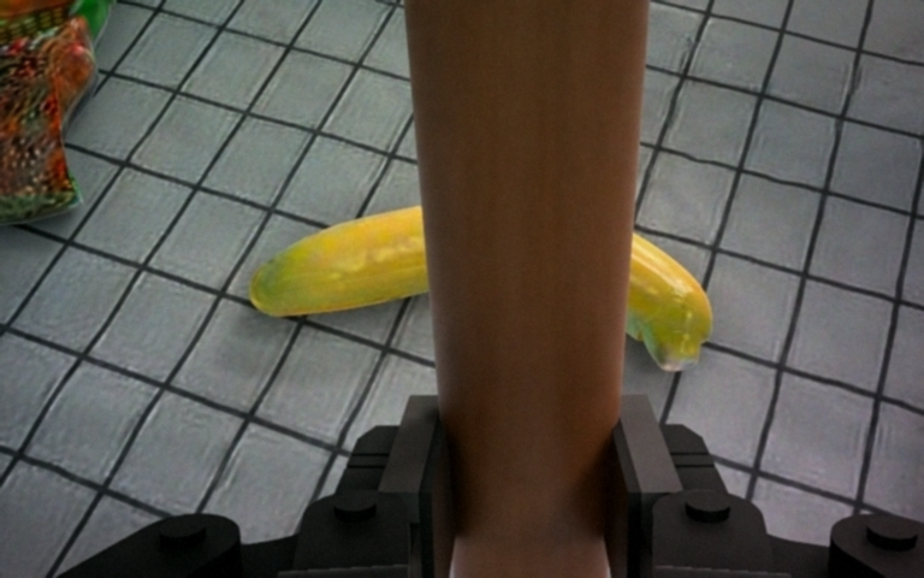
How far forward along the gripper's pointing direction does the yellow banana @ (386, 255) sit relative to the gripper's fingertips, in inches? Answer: Looks like 10 inches.
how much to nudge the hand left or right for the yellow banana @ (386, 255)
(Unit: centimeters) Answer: Approximately 5 centimeters left.
